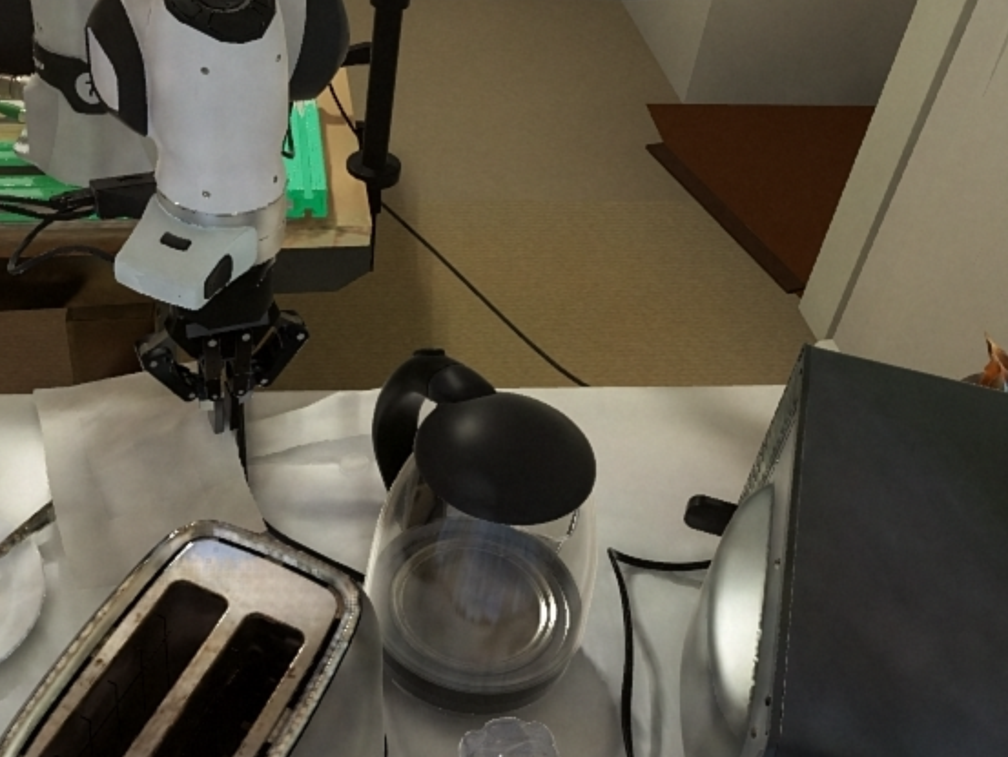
1. Whats the length of the glass electric kettle at [505, 621]
around 22.5 cm
2. how wide would u say the glass electric kettle at [505, 621] is
around 14.3 cm
3. The glass electric kettle at [505, 621] — depth?
around 75.0 cm
